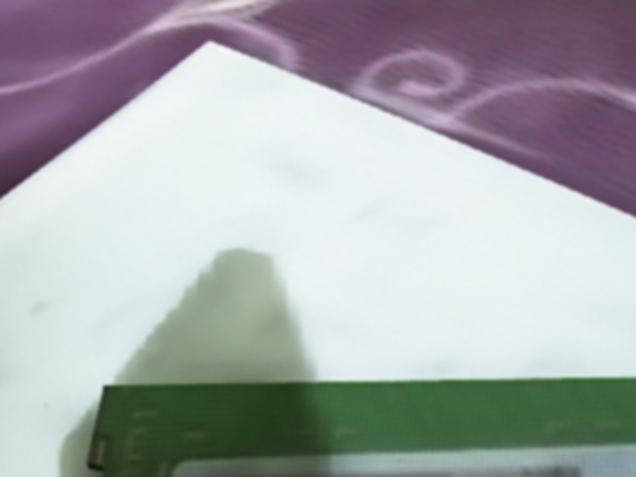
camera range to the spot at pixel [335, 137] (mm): 159
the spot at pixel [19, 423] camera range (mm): 127
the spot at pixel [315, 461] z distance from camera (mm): 117
